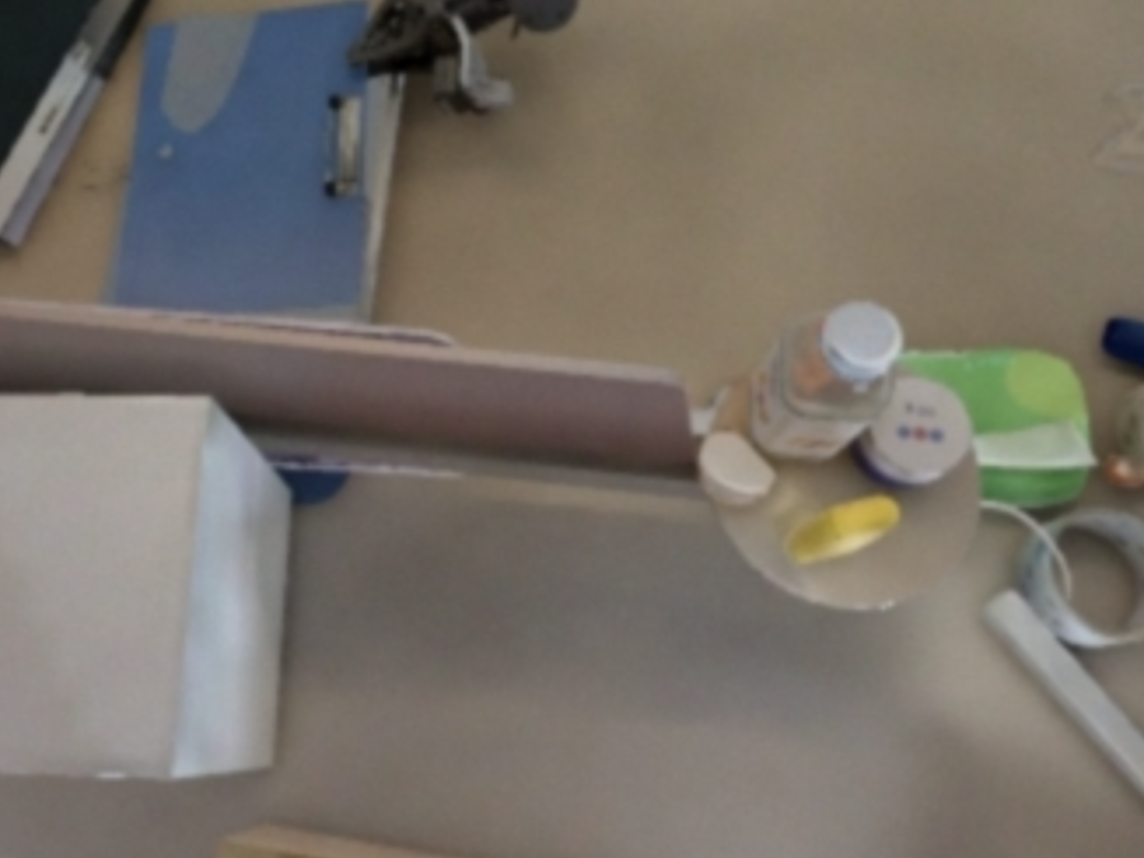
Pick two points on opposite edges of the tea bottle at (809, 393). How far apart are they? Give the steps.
Real span ≈ 7.1 cm
Opposite edges: (766, 359), (860, 433)
Apparent span = √((860 - 766)² + (433 - 359)²) = 120 px
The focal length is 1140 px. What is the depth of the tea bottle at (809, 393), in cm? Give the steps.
Distance = focal length × real span / apparent span = 1140 × 7.1 / 120 = 67.5 cm
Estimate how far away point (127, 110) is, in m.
1.115
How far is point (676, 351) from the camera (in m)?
0.983
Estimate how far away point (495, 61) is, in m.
1.102
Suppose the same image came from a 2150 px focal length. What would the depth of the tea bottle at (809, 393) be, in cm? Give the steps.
Distance = focal length × real span / apparent span = 2150 × 7.1 / 120 = 127.2 cm
